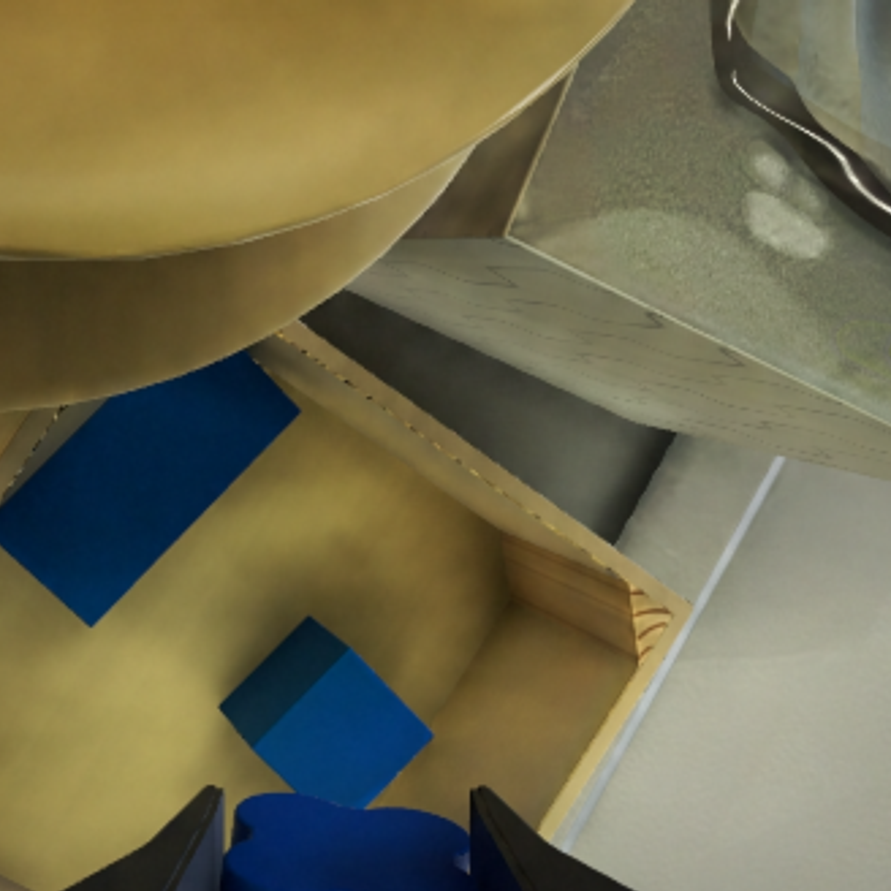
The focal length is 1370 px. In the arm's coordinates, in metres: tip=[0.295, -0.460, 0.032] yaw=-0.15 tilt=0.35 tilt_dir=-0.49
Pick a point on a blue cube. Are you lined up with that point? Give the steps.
Blue cube: at (327, 710)
Spot straight below the gripper: (187, 637)
Offset right in the picture ≈ 0.022 m
Offset up in the picture ≈ -0.010 m
Picture right, in the arm's axes = (cos(yaw), sin(yaw)) = (cos(-0.15), sin(-0.15)) = (0.989, -0.149)
Picture up, in the arm's axes = (-sin(yaw), cos(yaw)) = (0.149, 0.989)
Move = offset right · picture right + offset up · picture up = 0.022 · (0.989, -0.149) + (-0.010) · (0.149, 0.989) = (0.020, -0.013) m
Goal = tip + move = (0.295, -0.460) + (0.020, -0.013) = (0.315, -0.473) m
Length of the move = √(0.020² + (-0.013)²) = 0.024 m
Lined up (within 0.02 m)? 0.024 ≥ 0.02, so no
